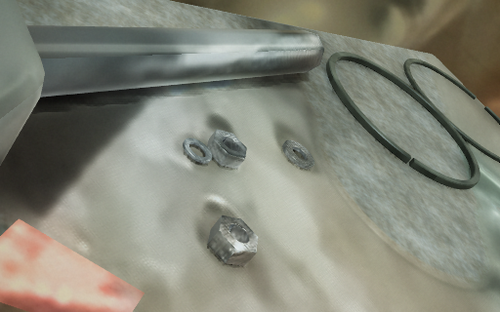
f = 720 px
(1) i need the depth for the dark grey piston ring located at (x=463, y=135)
Answer in cm.
Solution: Roughly 46.8 centimetres
(2) What is the depth value of the small silver nut located at (x=234, y=247) (cm)?
Solution: Roughly 21.7 centimetres
(3) Hey, how wide's the small silver nut located at (x=234, y=247) (cm)?
Solution: Roughly 1.6 centimetres
(4) i need the depth for the long steel bar
Answer in cm.
Solution: Roughly 23.1 centimetres
